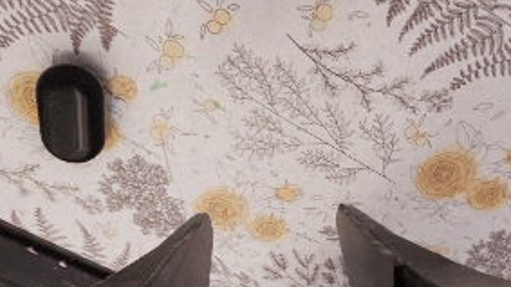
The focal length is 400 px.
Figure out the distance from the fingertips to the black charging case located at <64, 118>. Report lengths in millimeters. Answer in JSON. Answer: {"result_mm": 168}
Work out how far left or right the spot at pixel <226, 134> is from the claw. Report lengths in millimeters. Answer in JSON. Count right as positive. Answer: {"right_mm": -26}
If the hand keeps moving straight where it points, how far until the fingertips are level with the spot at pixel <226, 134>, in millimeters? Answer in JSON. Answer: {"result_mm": 117}
